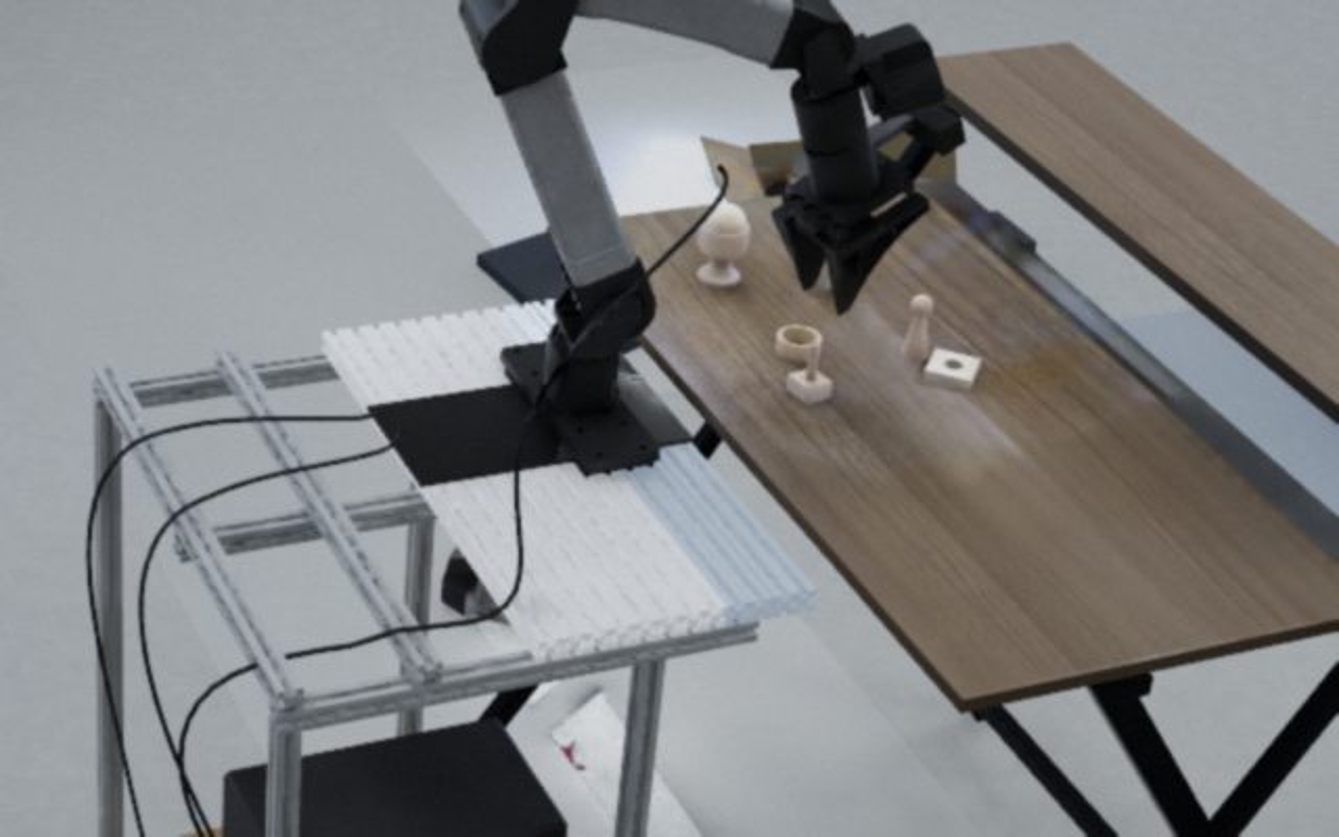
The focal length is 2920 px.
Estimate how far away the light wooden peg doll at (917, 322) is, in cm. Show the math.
Real size ≈ 6.1 cm
Edges: (914, 359), (920, 295)
Apparent size = √((920 − 914)² + (359 − 295)²) = 64 px
Distance = focal length × real size ÷ apparent size = 2920 × 6.1 ÷ 64 = 278.3 cm
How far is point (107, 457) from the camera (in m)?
2.561
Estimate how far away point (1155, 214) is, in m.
2.644
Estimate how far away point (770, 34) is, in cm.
233.8
